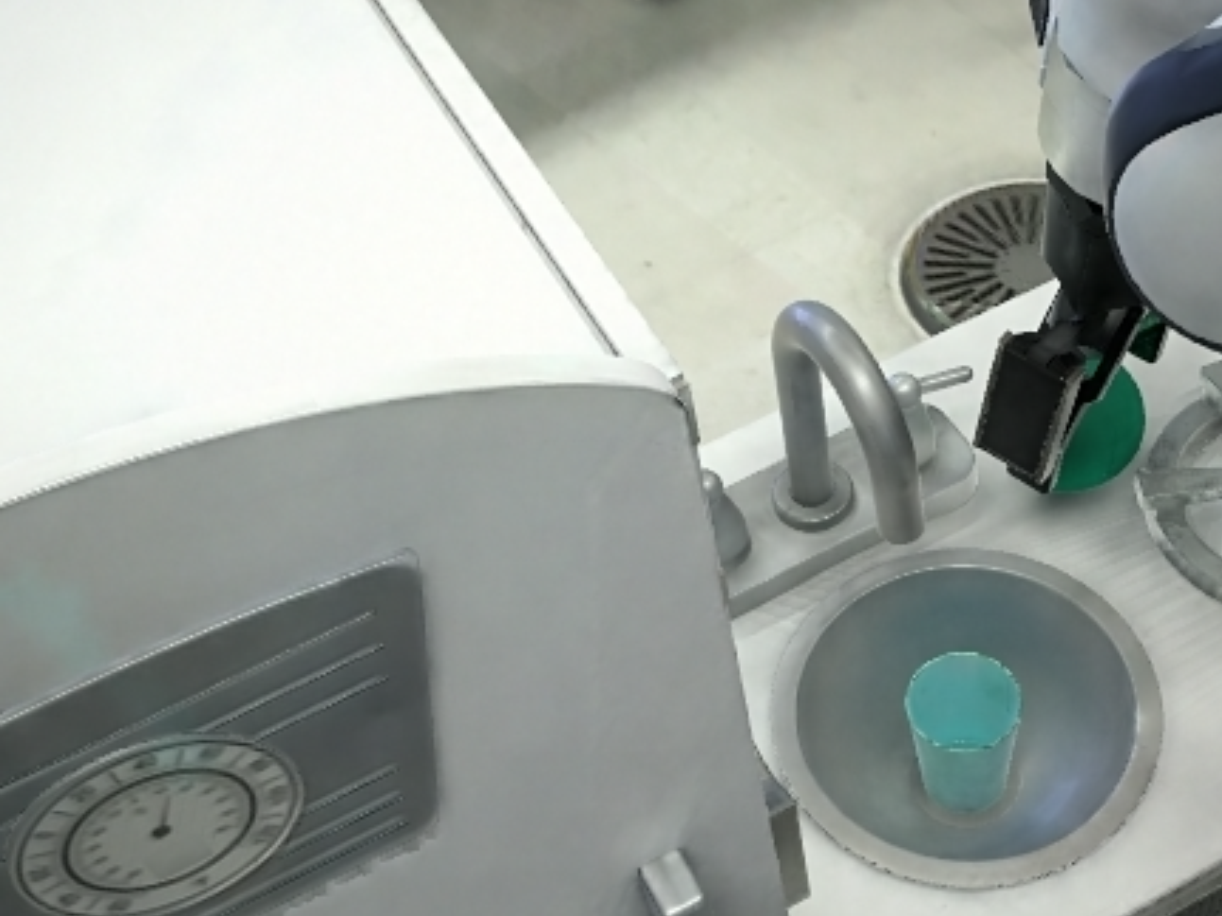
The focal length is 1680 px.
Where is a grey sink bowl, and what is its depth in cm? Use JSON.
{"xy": [1073, 665], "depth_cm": 75.7}
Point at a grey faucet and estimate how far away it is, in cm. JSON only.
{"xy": [871, 406], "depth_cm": 62.6}
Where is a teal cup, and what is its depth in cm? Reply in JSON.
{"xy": [973, 733], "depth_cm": 76.7}
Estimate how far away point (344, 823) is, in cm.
36.6
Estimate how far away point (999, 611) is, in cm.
77.1
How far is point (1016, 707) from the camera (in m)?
0.718
